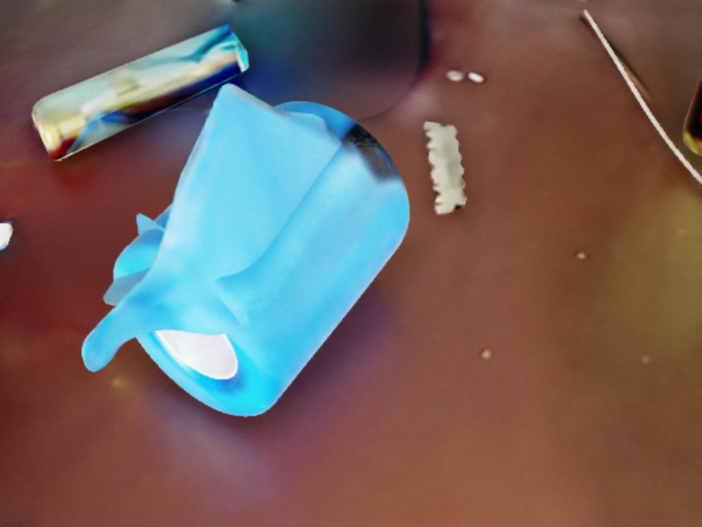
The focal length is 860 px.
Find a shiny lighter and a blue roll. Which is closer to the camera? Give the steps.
Shiny lighter: at (101, 110), depth ≈ 28.2 cm
Blue roll: at (256, 190), depth ≈ 18.3 cm
Compare the depths: 18.3 < 28.2
Closer to the camera: blue roll
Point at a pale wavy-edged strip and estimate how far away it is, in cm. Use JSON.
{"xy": [450, 166], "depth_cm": 26.0}
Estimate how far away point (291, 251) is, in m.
0.184
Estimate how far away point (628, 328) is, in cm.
21.6
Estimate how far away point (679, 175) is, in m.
0.251
